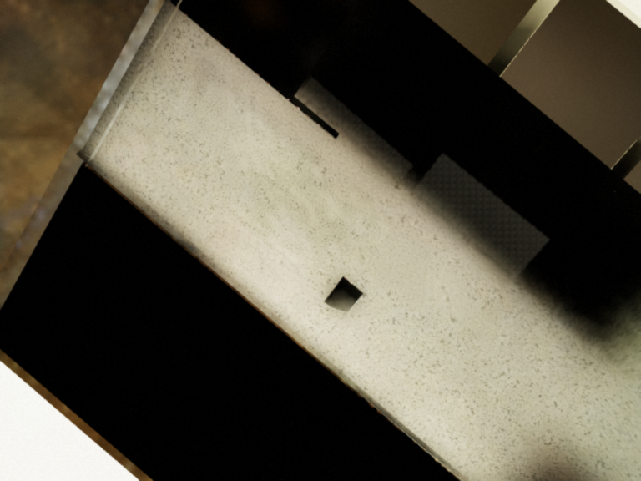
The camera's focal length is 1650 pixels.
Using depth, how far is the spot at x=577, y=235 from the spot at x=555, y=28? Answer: 0.51 m
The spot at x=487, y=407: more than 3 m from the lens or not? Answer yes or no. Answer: yes
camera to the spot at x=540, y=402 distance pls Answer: 4.11 m
